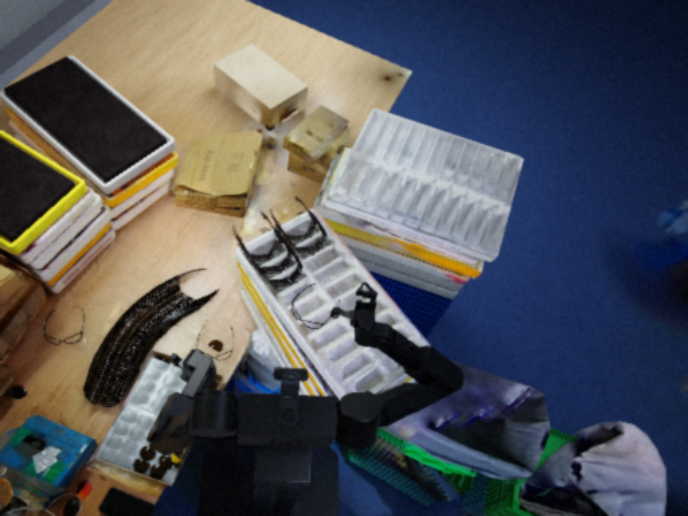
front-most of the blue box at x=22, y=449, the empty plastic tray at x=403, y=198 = The blue box.
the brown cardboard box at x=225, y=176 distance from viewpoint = 2.54 m.
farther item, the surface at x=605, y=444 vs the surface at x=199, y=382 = The surface at x=605, y=444.
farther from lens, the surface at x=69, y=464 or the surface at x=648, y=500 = The surface at x=648, y=500.
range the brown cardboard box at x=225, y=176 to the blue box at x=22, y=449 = 1.33 m.
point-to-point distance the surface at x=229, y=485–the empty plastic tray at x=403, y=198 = 1.46 m.
